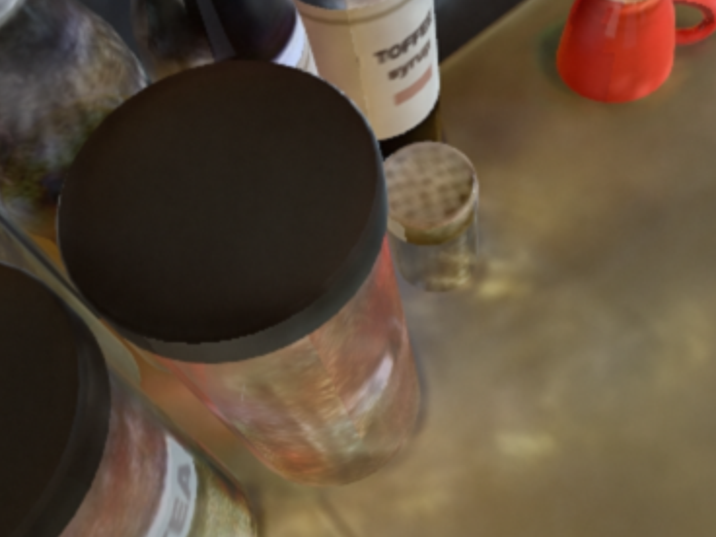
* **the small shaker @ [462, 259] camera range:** 37 cm
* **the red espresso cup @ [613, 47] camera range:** 41 cm
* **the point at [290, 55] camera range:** 29 cm
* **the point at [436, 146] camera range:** 35 cm
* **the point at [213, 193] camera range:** 22 cm
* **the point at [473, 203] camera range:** 34 cm
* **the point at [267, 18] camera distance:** 28 cm
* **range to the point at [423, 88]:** 36 cm
